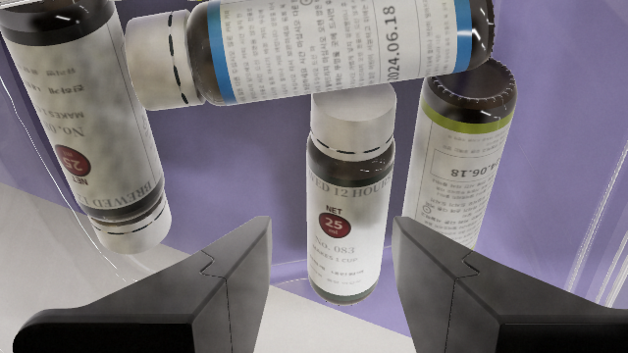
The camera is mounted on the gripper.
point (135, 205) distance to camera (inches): 6.5
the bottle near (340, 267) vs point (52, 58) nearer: point (52, 58)
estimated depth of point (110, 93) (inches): 5.5
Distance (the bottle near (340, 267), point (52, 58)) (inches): 3.9
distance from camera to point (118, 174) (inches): 6.1
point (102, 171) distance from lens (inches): 6.0
